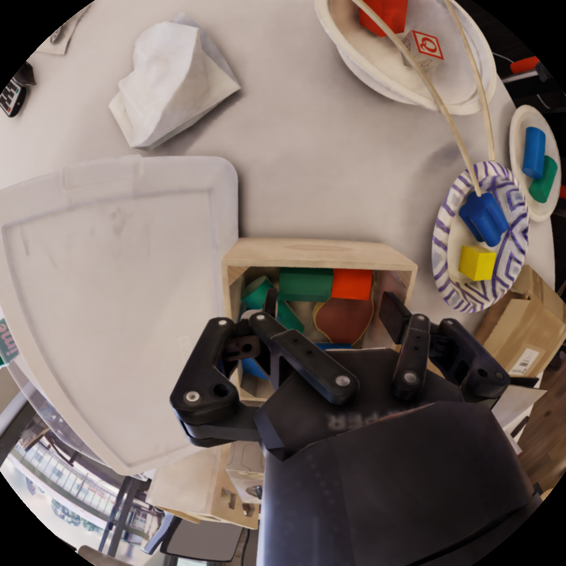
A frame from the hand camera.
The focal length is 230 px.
The camera sees the blue block at <488, 218> at a depth of 15 cm.
The straight-line distance between the blue block at <488, 218> and pixel <372, 315> is 15 cm.
In this image, the depth of pixel <332, 199> is roughly 18 cm.
